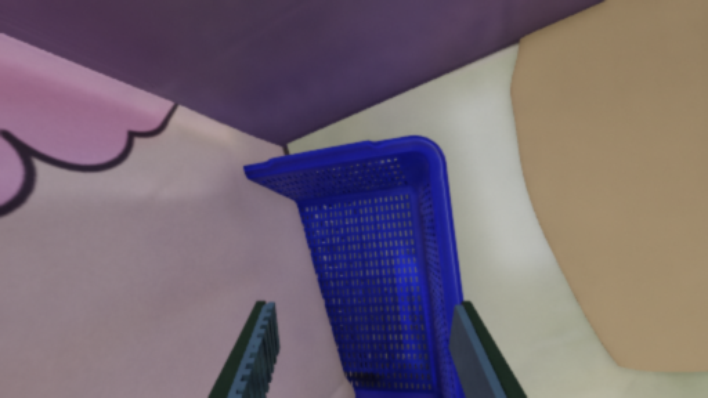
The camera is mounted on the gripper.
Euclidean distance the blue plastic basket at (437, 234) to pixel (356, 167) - 11.6 cm
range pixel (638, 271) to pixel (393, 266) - 26.7 cm
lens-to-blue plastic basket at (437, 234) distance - 30.2 cm
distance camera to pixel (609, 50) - 36.1 cm
